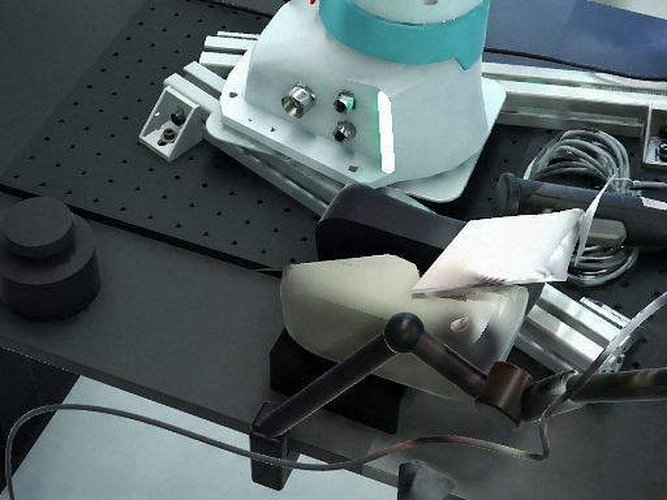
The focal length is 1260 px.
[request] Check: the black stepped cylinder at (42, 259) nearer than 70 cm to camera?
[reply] No.
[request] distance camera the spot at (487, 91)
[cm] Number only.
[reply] 108.6
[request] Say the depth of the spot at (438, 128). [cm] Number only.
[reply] 98.3
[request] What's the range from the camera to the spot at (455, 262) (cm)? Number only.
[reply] 81.4
